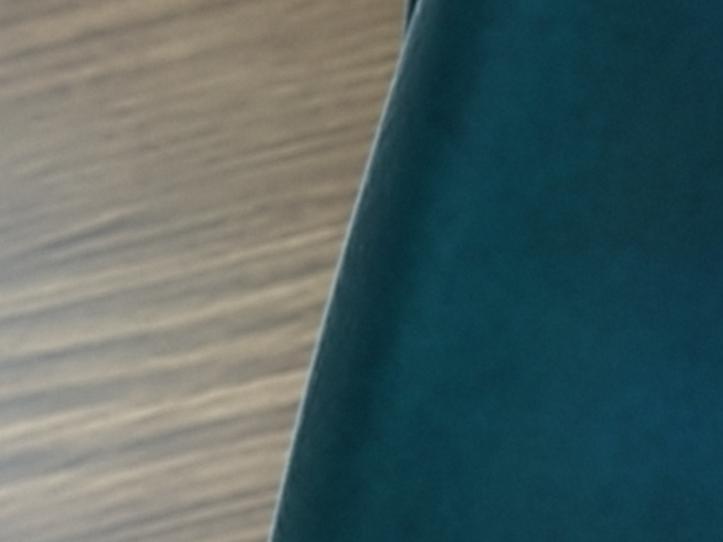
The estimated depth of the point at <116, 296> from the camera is 19.9 cm.
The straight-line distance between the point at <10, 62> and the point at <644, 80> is 11.6 cm.
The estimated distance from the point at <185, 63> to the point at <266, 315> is 3.1 cm.
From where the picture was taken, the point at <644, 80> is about 10.1 cm away.
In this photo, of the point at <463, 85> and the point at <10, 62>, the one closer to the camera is the point at <463, 85>.
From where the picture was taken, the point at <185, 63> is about 20.1 cm away.
